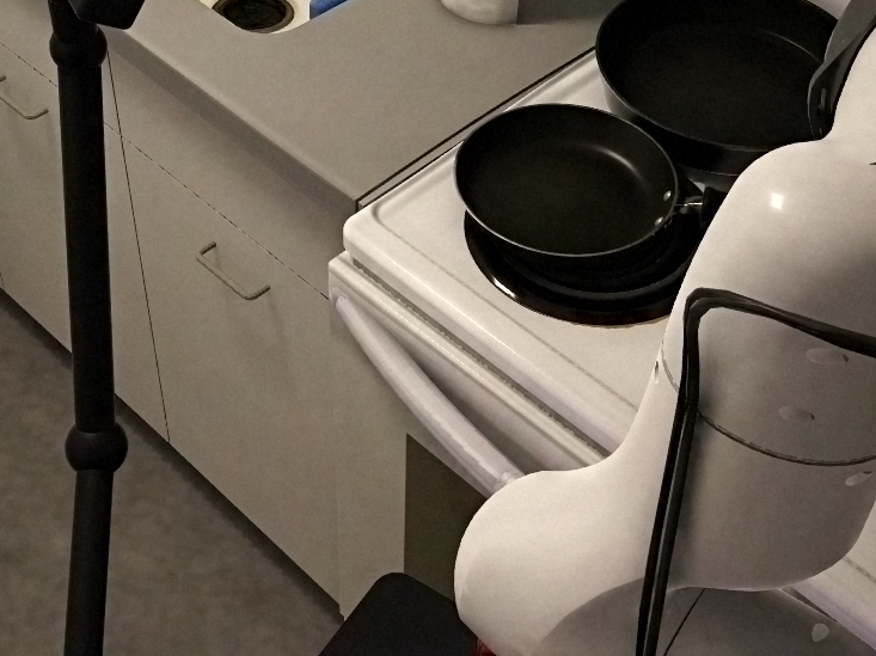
[request] narrower than 0.3 m, the small black frying pan near [538, 200]?
[reply] yes
[request] Tell me the distance from the viewpoint to the small black frying pan near [538, 200].
[reply] roughly 1.31 m
